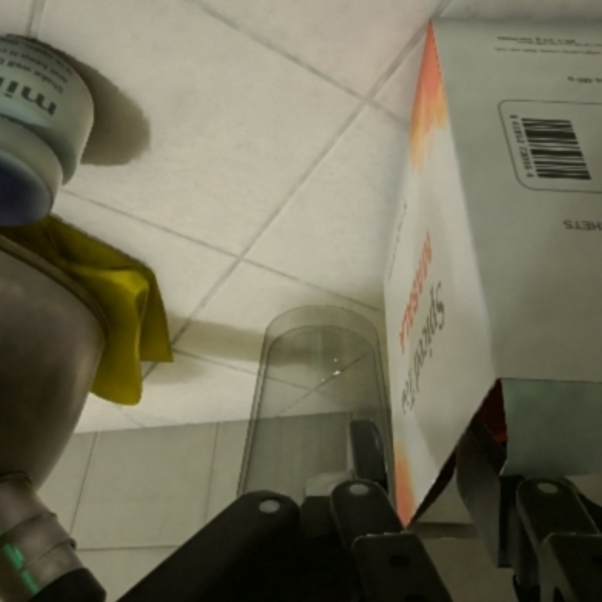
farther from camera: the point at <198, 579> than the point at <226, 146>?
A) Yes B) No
B) No
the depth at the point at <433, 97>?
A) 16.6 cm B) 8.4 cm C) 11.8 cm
A) 16.6 cm
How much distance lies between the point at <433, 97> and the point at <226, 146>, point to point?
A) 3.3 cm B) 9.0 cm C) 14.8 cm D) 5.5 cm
B) 9.0 cm
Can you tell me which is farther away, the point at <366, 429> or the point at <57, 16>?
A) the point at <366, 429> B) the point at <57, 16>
B) the point at <57, 16>
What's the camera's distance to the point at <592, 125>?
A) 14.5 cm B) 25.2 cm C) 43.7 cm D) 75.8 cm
A) 14.5 cm
